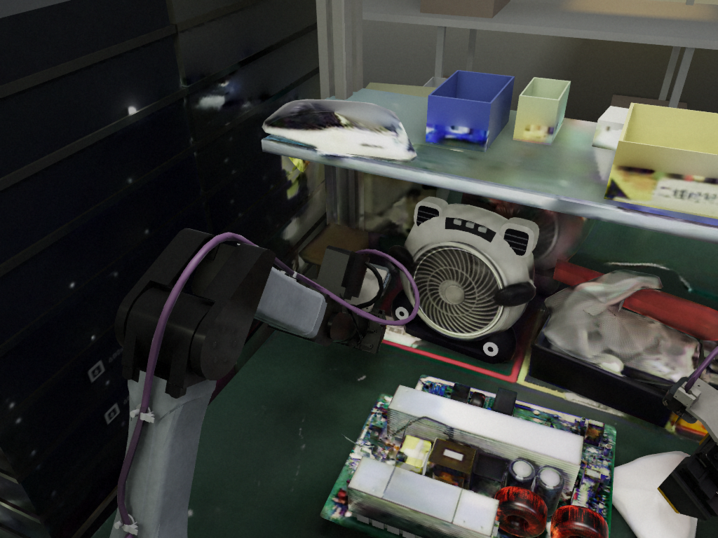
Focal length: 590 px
- Estimate how far from the lens the blue bin at (459, 123) is. Report lengths in millimetres.
= 826
- How far away does the small pale bin at (547, 119) sit from the point where this was shot? Report lengths in millimetres.
= 833
- Looking at this photo, what's the depth of the black tray at (564, 368)? Report lengths in millimetres.
= 912
- what depth is the surface at (492, 234) at
Report lengths in millimetres.
= 911
- Which is more close to camera, the surface at (201, 219) or the surface at (124, 492)?
= surface at (124, 492)
